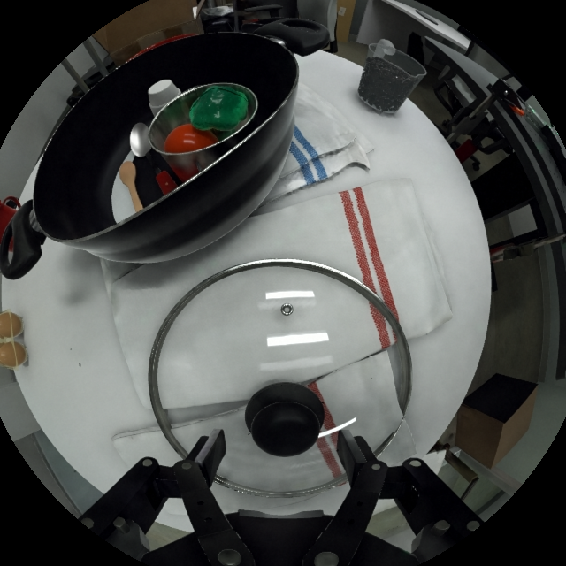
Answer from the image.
The distance from the camera to the black pot at (x=195, y=222) is eleven centimetres.
The depth gap between the green toy vegetable at (x=207, y=111) and the farther red handled utensil at (x=141, y=146) is six centimetres.
By my estimate, the spot at (x=321, y=96) is twenty-one centimetres from the camera.
Measured from the camera, the spot at (x=211, y=134) is fifteen centimetres away.
The estimated depth of the spot at (x=337, y=68) from the camera is twenty-three centimetres.
Of the spot at (x=473, y=368) and the spot at (x=84, y=210), the one farther from the camera is the spot at (x=473, y=368).
A string stretched from the spot at (x=321, y=96) to the red handled utensil at (x=141, y=146) would measure twenty-four centimetres.
The spot at (x=385, y=141) has a depth from the camera of twenty-one centimetres.
